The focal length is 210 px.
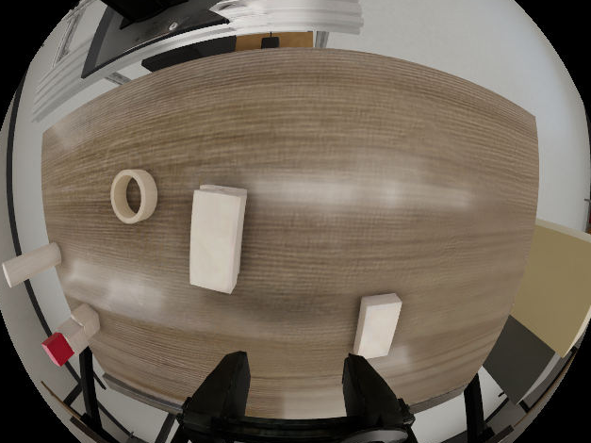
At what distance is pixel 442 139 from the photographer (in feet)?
0.423

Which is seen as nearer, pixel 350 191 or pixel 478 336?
pixel 350 191

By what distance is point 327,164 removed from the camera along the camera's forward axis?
13.5cm

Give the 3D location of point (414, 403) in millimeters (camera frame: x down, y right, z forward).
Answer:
(269, 174, 197)

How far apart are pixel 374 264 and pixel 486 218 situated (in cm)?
12.3

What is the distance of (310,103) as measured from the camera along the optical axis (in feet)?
0.416

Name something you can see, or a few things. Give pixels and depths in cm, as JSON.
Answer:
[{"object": "wooden ring", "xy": [138, 174], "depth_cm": 12.1}, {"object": "wooden cylinder", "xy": [58, 261], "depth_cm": 15.1}, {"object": "plain wooden block", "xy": [90, 322], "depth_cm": 15.3}, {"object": "wooden cuboid", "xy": [221, 221], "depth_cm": 11.2}]

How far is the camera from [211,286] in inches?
4.75

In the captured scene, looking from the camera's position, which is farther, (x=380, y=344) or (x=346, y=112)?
(x=380, y=344)

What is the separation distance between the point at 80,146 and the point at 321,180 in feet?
0.801

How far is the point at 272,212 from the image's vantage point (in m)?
0.142

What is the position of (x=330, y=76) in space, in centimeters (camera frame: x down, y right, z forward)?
(-10.0, 2.4, 12.2)

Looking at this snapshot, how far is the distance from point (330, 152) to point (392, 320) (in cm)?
13.5

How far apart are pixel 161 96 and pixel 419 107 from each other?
198 millimetres

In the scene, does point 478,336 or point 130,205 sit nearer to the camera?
point 130,205

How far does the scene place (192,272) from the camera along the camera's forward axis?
0.391ft

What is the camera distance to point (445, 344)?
6.70 inches

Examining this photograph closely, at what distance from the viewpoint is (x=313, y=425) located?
58mm
